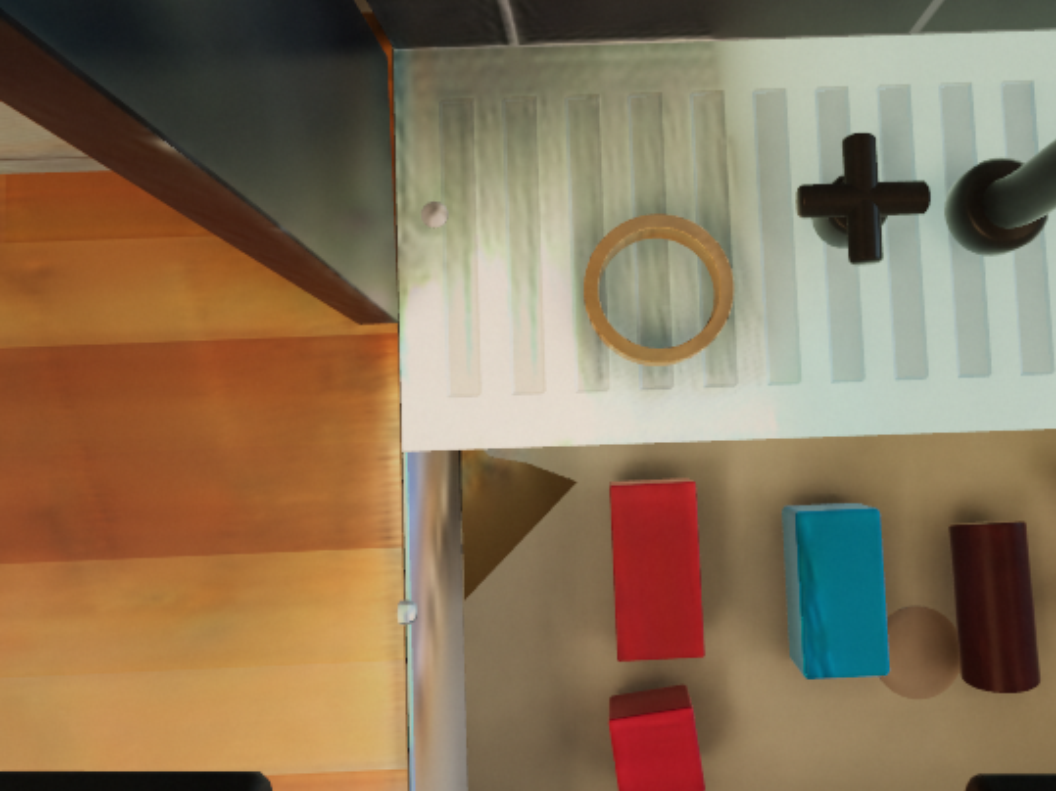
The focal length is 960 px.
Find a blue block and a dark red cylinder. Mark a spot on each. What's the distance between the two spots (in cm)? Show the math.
Blue block: at (833, 596), depth ≈ 32.9 cm
Dark red cylinder: at (1002, 604), depth ≈ 33.3 cm
Gap across the image ≈ 5.9 cm
Depth gap = 33.3 − 32.9 = 0.4 cm
Straight-line distance = √(gap across the image² + depth gap²) = √(5.9² + 0.4²) = 5.9 cm
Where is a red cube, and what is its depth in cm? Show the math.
Location: (659, 715)
Opposite edges: (613, 751), (697, 738)
Apparent size = √((697 − 613)² + (751 − 738)²) = 85 px
Real size ≈ 2.8 cm
Distance = focal length × real size / apparent size = 960 × 2.8 / 85 = 31.6 cm
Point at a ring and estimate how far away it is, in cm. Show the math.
Location: (622, 345)
Opposite edges: (659, 213), (659, 366)
Apparent size = 366 − 213 = 153 px
Real size ≈ 4.1 cm
Distance = focal length × real size / apparent size = 960 × 4.1 / 153 = 25.7 cm
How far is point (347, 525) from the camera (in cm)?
26.7
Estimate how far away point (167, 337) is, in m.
0.270
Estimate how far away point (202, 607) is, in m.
0.264
